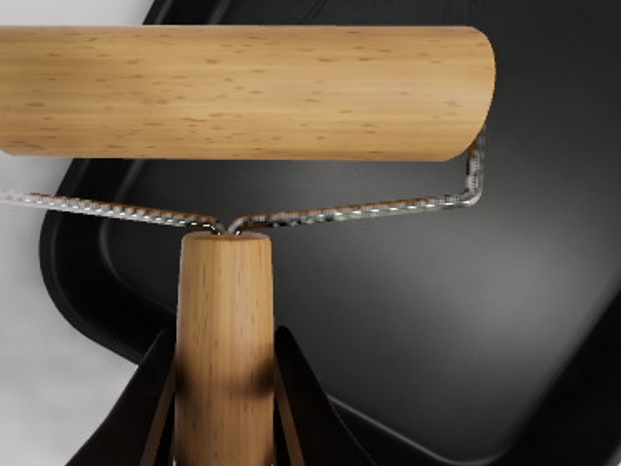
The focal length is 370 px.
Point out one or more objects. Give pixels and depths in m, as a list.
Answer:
- wooden double ended rolling pin [230,351]: 0.077 m

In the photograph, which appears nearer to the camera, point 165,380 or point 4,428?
point 165,380

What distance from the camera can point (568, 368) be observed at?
0.197m

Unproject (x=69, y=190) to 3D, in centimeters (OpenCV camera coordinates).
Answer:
(-9.0, -1.6, 11.8)

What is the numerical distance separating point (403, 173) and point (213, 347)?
12.1cm

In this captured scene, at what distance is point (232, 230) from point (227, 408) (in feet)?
0.127

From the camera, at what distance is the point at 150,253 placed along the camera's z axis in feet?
0.494

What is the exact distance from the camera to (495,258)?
184 mm

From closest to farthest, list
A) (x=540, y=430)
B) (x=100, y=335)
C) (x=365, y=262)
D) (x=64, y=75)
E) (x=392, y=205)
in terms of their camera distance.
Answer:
(x=64, y=75), (x=392, y=205), (x=100, y=335), (x=365, y=262), (x=540, y=430)

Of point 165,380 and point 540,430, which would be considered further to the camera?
point 540,430

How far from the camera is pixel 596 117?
185mm

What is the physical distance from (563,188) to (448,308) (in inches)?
2.74

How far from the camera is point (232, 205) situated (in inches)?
6.14

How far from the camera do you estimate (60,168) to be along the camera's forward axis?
139 millimetres

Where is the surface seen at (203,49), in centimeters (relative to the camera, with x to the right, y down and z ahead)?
(-2.2, -3.6, 6.8)

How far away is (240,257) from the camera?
7.7 centimetres

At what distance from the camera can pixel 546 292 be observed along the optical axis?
19.1 cm

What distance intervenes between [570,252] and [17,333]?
249 mm
